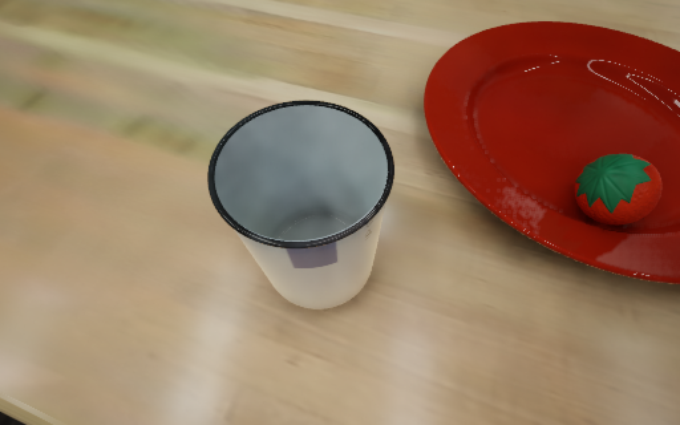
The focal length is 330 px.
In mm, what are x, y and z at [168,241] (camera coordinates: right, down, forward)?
(-115, 19, 218)

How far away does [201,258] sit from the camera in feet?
0.693

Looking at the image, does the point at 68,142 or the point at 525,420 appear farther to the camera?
the point at 68,142

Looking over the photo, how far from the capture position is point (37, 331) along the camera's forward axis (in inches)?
7.40

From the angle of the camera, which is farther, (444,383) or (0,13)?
(0,13)

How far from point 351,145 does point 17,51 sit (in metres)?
0.397

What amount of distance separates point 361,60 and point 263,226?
213 millimetres

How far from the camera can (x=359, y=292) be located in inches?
7.83

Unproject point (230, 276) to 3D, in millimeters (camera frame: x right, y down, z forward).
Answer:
(-69, 40, 205)

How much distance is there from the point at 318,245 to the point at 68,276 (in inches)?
7.50

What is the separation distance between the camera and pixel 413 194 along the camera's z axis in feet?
0.777

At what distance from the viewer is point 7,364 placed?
0.586 feet

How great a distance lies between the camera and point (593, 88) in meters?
0.293

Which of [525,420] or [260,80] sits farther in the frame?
[260,80]

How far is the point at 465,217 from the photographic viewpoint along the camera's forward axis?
22.7cm

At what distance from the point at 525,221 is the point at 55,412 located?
0.909 ft

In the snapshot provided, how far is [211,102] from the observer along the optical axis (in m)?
0.290
